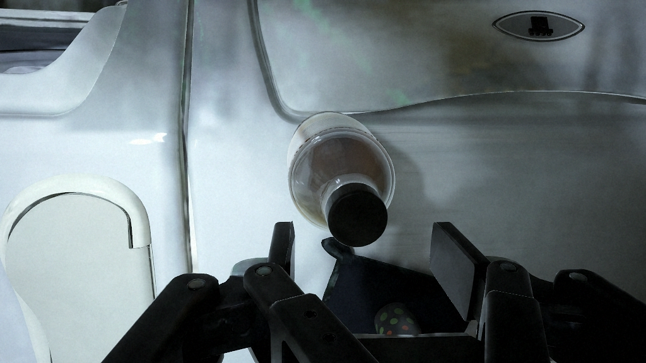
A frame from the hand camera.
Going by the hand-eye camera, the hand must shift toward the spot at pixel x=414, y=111 up.
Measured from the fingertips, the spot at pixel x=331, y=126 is 10.3 cm away.
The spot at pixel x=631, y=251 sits 40.7 cm from the gripper's fingertips.
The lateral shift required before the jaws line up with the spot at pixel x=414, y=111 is 8.8 cm right.
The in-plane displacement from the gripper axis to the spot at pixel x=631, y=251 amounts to 32.4 cm right and 12.7 cm down.
